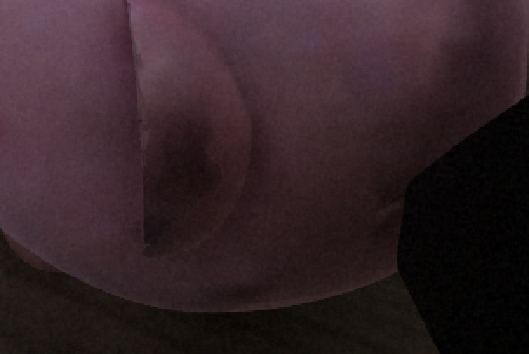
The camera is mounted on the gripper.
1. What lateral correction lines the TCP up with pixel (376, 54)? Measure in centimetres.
right: 4.1 cm
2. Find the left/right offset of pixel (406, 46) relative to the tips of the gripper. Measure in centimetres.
right: 4.7 cm
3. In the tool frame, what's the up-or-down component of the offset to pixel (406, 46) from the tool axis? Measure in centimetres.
up: 0.4 cm
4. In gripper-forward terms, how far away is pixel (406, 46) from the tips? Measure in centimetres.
5.1 cm
